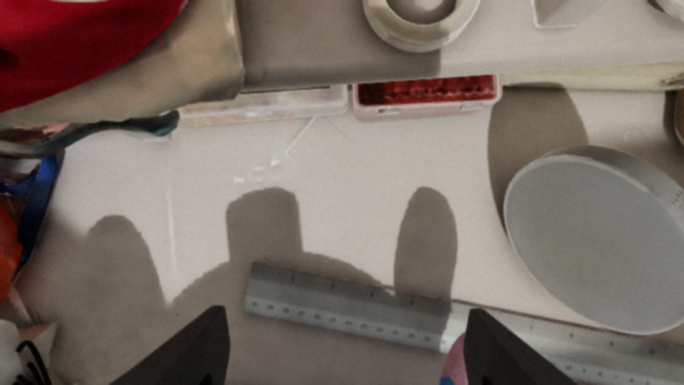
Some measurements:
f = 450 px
Q: Between the round grey mirror @ column 594, row 198 and the dark blue straps @ column 37, row 206, how much farther out is the latter?
A: 65 mm.
Q: Between point column 70, row 28 and point column 18, row 230, how much farther out is the latter?
A: 172 mm.
Q: Between point column 217, row 85 and point column 608, row 70, how much farther out is the latter?
A: 86 mm.
Q: Between point column 208, row 320 and point column 293, row 272, how much farther out is the latter?
A: 185 mm.
